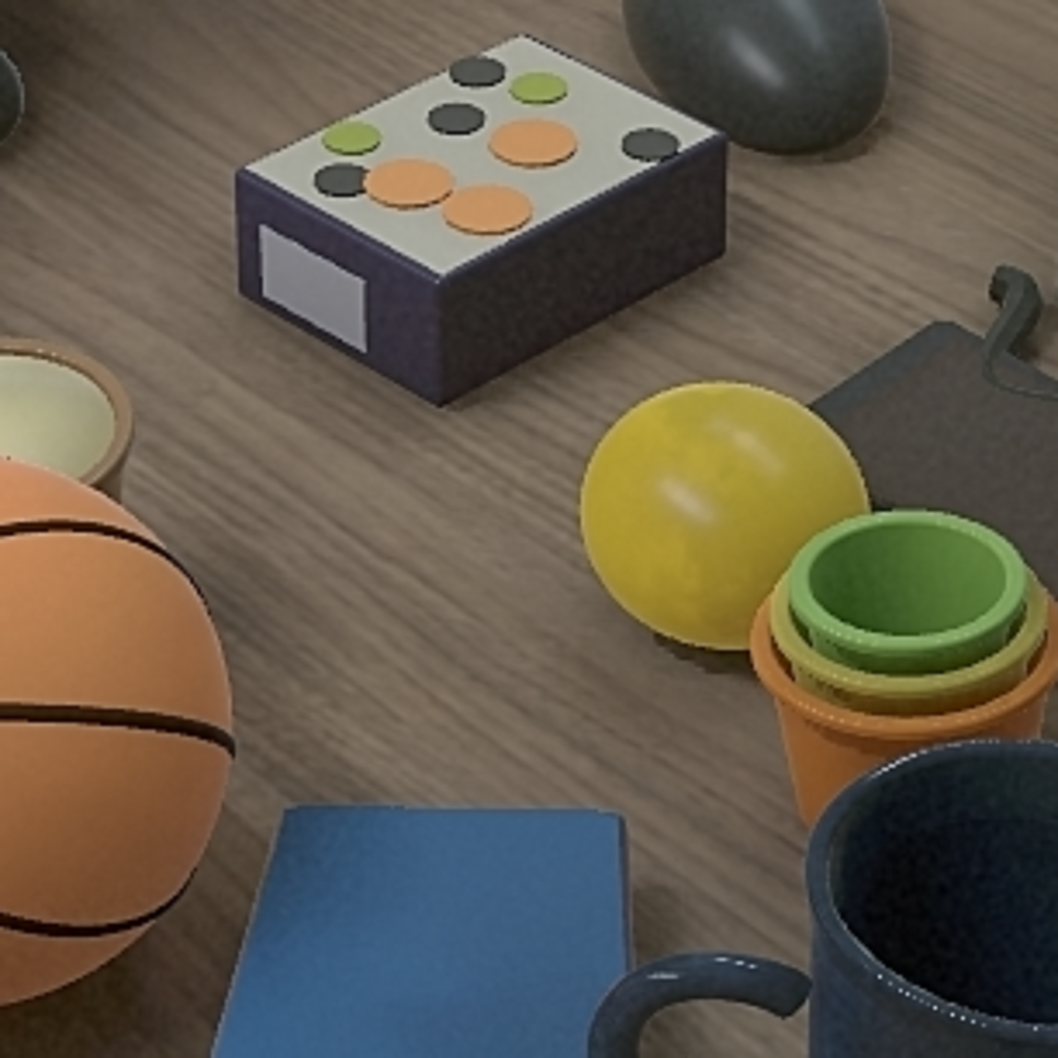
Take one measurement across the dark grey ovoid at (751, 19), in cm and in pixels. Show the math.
Real span ≈ 7.4 cm
Edge pixels: (622, 19), (888, 19)
Span in the image = 888 - 622 = 266 px
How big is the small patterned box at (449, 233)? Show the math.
Real span ≈ 11.5 cm
Edge pixels: (282, 317), (689, 114)
Span in the image = √((689 - 282)² + (317 - 114)²) = 455 px
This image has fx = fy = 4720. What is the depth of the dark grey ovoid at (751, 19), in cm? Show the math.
Distance = focal length · real span / span in the image = 4720 · 7.4 / 266 = 131.3 cm
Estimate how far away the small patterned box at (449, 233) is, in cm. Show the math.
Distance = focal length · real span / span in the image = 4720 · 11.5 / 455 = 119.3 cm
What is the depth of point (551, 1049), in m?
0.91
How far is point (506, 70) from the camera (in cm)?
120.9
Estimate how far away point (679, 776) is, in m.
1.02
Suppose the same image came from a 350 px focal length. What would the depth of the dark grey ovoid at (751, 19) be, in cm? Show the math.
Distance = focal length · real span / span in the image = 350 · 7.4 / 266 = 9.7 cm
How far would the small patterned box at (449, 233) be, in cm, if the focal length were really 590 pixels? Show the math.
Distance = focal length · real span / span in the image = 590 · 11.5 / 455 = 14.9 cm
